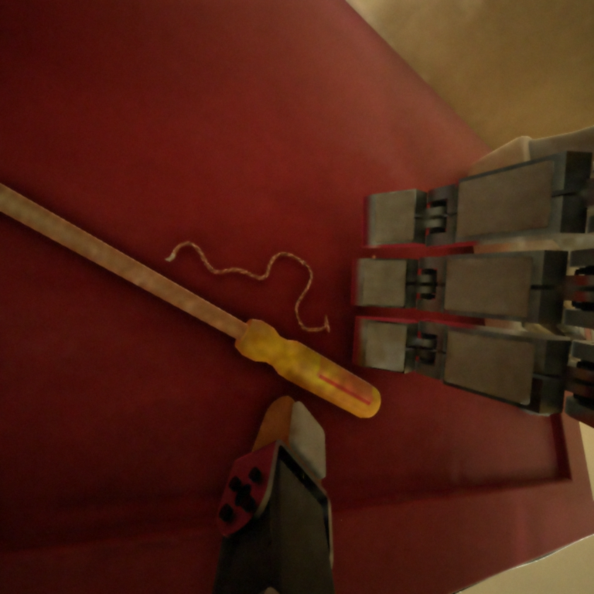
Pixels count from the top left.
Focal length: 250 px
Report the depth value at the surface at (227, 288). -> Roughly 13.2 centimeters from the viewpoint.
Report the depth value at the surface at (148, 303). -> Roughly 11.2 centimeters from the viewpoint.
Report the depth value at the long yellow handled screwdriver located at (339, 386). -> Roughly 13.1 centimeters from the viewpoint.
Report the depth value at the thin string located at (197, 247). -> Roughly 12.6 centimeters from the viewpoint.
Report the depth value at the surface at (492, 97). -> Roughly 30.8 centimeters from the viewpoint.
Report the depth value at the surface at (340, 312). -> Roughly 16.6 centimeters from the viewpoint.
